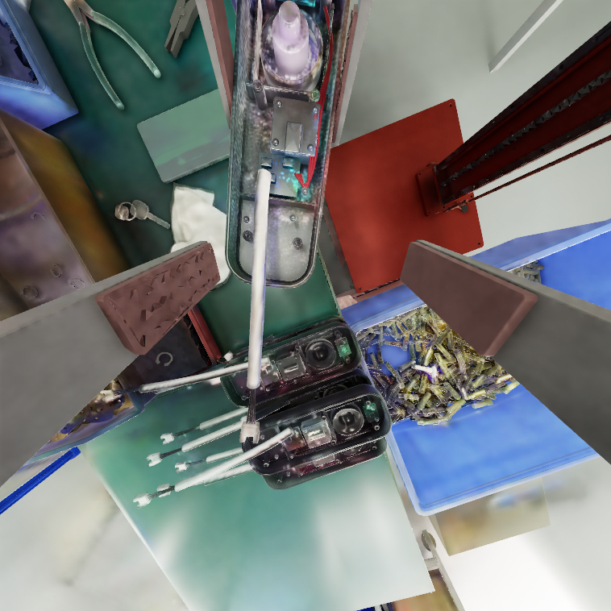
How far into the scene is the spot at (x=14, y=486), counting from the camera?
A) 517 mm
B) 254 mm

B)

What's the depth of the black open casing at (x=301, y=432) in this frame?
A) 130 mm
B) 260 mm

B)

What's the distance from my viewpoint to the spot at (x=194, y=602)?
A) 405 mm
B) 606 mm
C) 906 mm

A)

For the log: distance between the spot at (x=385, y=568) and the brown tray at (x=17, y=134)?
A) 511 mm
B) 275 mm
C) 148 mm
D) 950 mm

D)

Distance of the black open casing at (x=301, y=432) relative to the spot at (x=430, y=115)?
A) 1091 mm
B) 609 mm

A)

